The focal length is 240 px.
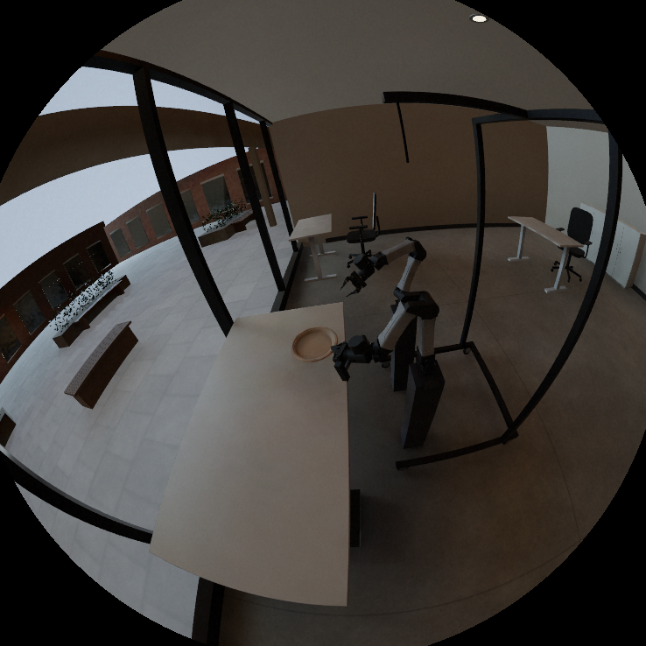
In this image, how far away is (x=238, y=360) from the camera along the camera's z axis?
1.327 metres

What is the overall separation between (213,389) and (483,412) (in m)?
1.859

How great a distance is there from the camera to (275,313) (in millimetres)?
1644

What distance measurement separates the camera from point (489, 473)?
106.9 cm

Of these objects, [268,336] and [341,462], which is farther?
[268,336]

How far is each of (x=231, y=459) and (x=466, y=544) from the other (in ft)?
4.619

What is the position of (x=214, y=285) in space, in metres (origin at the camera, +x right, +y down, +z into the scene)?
(-0.741, -0.253, 1.505)

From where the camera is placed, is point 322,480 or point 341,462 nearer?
point 322,480

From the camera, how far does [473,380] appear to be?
1.679 meters

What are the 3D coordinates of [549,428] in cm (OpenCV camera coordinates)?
(172.5, 81.4, 109.9)

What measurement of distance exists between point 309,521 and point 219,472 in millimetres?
425

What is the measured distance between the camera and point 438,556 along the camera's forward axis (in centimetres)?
77.1

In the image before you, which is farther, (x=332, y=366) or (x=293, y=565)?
(x=332, y=366)

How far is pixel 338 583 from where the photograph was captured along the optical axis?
1.343ft

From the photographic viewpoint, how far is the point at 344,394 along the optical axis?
1016mm

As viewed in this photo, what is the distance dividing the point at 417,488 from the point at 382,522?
0.303 m

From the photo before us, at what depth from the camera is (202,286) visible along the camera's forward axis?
1.469 metres

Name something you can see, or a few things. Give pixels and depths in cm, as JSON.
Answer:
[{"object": "light brown plate", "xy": [316, 349], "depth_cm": 109.9}]
